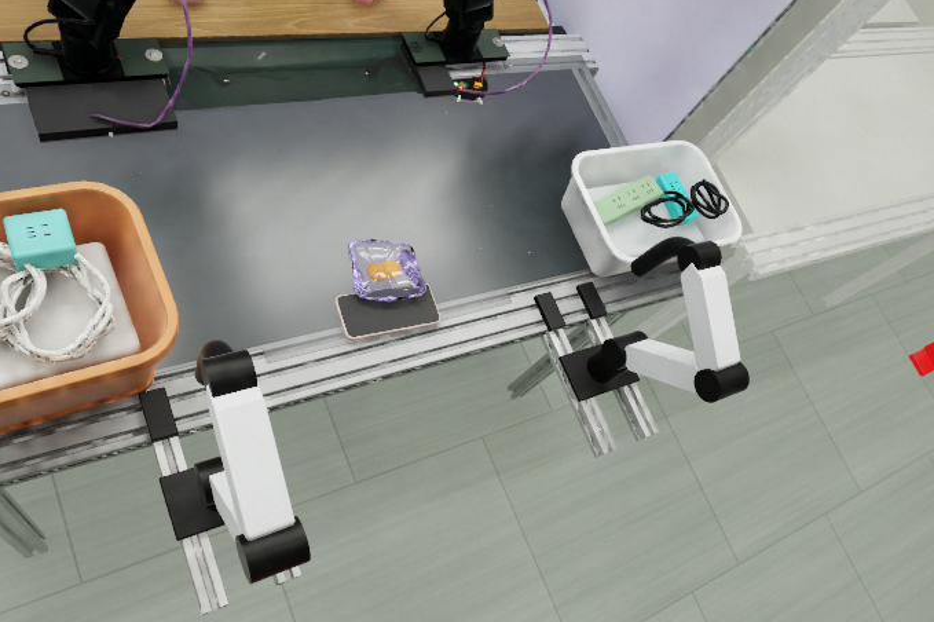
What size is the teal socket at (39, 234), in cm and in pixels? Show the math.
Real size: about 6.4 cm
Edge pixels: (36, 211), (44, 268)
Size in pixels = sqrt((44 - 36)^2 + (268 - 211)^2) = 58 px
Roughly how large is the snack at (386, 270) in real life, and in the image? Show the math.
Real size: about 10.0 cm
Edge pixels: (353, 270), (419, 270)
Size in pixels = 419 - 353 = 66 px
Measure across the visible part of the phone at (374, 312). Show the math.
Real size: about 15.1 cm
Edge pixels: (340, 319), (434, 301)
Size in pixels = sqrt((434 - 340)^2 + (319 - 301)^2) = 96 px
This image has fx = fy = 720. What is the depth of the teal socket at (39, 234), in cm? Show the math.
Distance from the camera = focal length * real size / size in pixels = 720 * 6.4 / 58 = 79.4 cm
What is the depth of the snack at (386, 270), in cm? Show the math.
Distance from the camera = focal length * real size / size in pixels = 720 * 10.0 / 66 = 109.1 cm
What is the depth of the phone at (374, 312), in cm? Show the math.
Distance from the camera = focal length * real size / size in pixels = 720 * 15.1 / 96 = 113.2 cm
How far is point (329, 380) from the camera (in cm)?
101.7
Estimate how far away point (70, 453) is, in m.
0.859
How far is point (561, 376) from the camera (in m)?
1.181
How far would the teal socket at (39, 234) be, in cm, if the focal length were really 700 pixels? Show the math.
Distance from the camera = focal length * real size / size in pixels = 700 * 6.4 / 58 = 77.2 cm
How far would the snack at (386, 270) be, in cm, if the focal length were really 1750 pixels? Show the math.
Distance from the camera = focal length * real size / size in pixels = 1750 * 10.0 / 66 = 265.2 cm
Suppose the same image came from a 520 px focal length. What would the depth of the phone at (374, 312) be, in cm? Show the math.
Distance from the camera = focal length * real size / size in pixels = 520 * 15.1 / 96 = 81.8 cm
